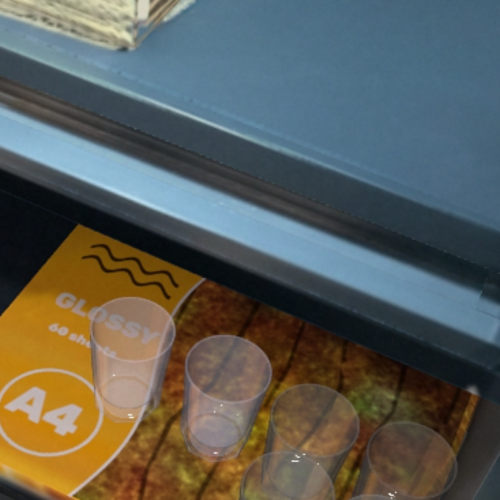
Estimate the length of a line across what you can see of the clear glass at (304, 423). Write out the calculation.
Real size ≈ 5.0 cm
Endpoints: (271, 408), (354, 445)
Apparent size = √((354 - 271)² + (445 - 408)²) = 91 px
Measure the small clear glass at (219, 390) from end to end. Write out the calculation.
Real size ≈ 7.9 cm
Endpoints: (195, 454), (240, 338)
Apparent size = √((240 - 195)² + (454 - 338)²) = 124 px
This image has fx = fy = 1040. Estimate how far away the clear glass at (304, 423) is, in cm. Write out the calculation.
Depth = focal length × real size / apparent size = 1040 × 5.0 / 91 = 57.1 cm
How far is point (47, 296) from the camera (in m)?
0.718
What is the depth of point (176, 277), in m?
0.742
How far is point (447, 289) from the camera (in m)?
0.392
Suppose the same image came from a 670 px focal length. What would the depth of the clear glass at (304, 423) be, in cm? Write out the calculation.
Depth = focal length × real size / apparent size = 670 × 5.0 / 91 = 36.8 cm
